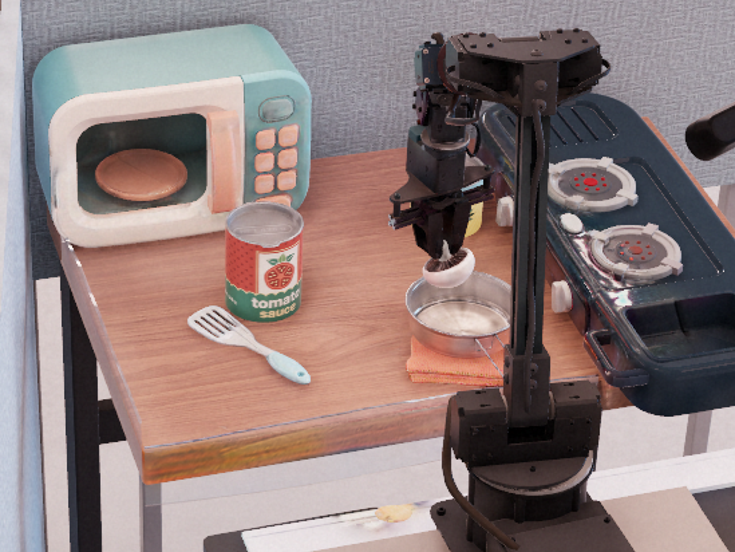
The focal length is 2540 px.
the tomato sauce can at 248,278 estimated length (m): 0.10
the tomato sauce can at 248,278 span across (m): 0.07
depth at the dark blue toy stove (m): 2.24
